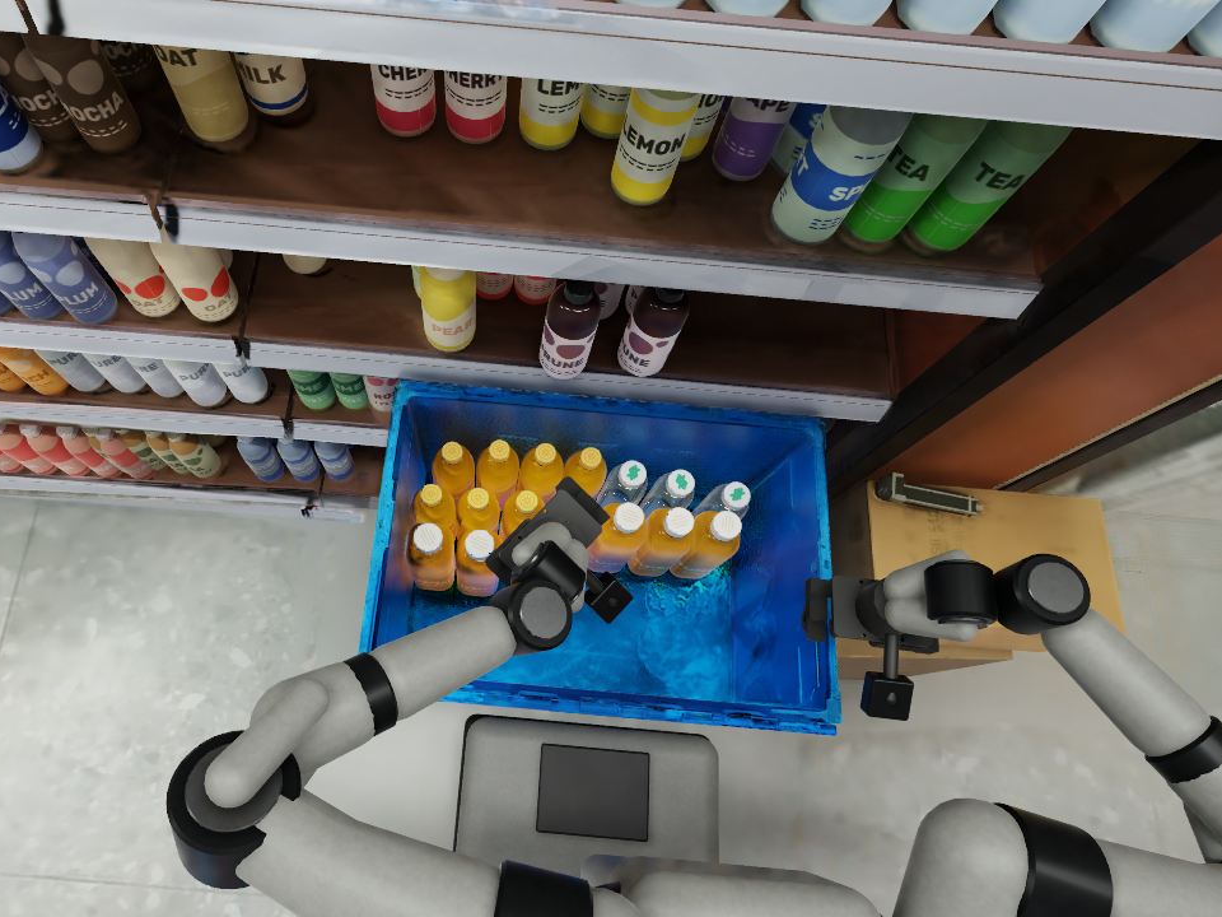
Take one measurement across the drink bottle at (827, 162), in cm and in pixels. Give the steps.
Physical size ≈ 6.7 cm
Endpoints: (803, 148), (866, 186)
Size in pixels = sqrt((866 - 803)^2 + (186 - 148)^2) = 74 px
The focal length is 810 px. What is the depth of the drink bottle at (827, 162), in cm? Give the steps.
Distance from the camera = focal length * physical size / size in pixels = 810 * 6.7 / 74 = 73.3 cm
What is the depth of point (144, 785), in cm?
162.4
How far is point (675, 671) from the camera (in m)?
1.301
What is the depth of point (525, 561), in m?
0.770
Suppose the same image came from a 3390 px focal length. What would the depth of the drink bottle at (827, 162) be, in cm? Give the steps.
Distance from the camera = focal length * physical size / size in pixels = 3390 * 6.7 / 74 = 306.9 cm
